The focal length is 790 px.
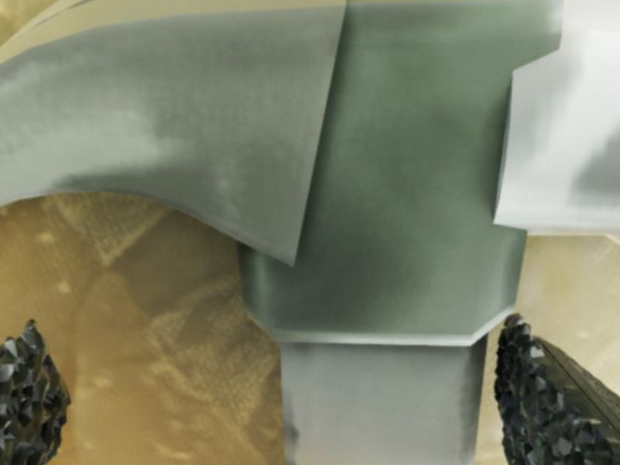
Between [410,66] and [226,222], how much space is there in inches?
1.14

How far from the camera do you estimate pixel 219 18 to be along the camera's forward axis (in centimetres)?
8.0

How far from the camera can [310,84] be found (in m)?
0.08

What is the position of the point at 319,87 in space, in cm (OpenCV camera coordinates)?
(0.1, -1.5, 8.2)

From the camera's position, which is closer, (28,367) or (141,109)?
(141,109)

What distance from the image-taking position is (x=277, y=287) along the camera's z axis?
10.1cm

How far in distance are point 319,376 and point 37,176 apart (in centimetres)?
4.9

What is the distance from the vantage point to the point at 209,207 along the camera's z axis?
9.3 cm

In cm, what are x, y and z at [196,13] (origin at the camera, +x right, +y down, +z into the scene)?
(-1.2, -2.2, 8.0)

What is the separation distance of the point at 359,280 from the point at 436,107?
26 mm

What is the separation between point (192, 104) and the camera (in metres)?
0.09

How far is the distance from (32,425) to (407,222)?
6.0cm

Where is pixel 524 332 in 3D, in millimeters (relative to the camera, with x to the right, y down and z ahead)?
(30, 14, 110)

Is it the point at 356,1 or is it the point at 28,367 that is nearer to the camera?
the point at 356,1

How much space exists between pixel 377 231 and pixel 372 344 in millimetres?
23

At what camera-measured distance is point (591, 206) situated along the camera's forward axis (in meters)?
0.09

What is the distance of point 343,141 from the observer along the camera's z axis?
87 mm

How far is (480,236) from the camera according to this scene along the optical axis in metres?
0.09

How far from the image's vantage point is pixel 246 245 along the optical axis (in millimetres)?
101

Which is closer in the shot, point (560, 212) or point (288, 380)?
point (560, 212)

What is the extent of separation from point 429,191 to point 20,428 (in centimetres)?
6.4
